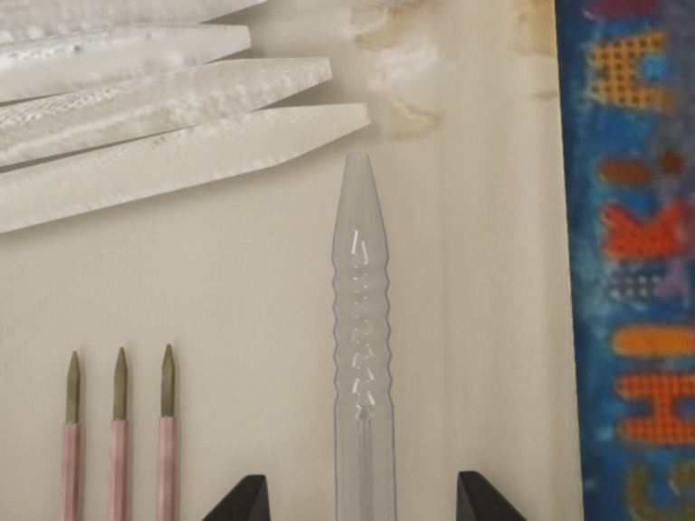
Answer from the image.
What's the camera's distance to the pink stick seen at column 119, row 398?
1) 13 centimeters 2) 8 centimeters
1

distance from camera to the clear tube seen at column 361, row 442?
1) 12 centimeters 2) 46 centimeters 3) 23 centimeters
1

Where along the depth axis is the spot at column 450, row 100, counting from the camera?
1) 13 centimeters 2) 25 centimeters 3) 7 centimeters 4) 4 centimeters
1

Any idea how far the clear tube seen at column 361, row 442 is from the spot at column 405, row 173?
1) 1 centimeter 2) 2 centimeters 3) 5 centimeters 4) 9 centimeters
3

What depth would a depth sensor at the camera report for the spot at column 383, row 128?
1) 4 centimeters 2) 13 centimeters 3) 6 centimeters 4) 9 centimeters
2

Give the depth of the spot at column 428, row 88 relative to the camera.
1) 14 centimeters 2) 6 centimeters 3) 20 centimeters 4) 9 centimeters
1

